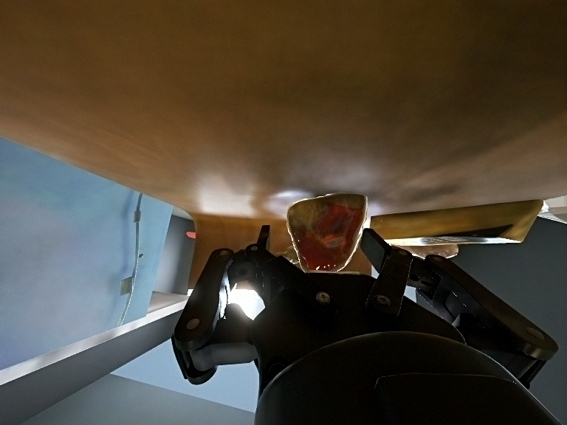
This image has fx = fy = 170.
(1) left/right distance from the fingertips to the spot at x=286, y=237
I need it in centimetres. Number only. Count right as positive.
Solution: -2.6
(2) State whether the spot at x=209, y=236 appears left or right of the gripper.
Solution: left
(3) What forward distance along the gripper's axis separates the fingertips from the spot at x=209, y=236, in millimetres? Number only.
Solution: 132
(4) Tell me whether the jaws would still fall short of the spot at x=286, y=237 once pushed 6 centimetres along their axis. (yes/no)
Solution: yes
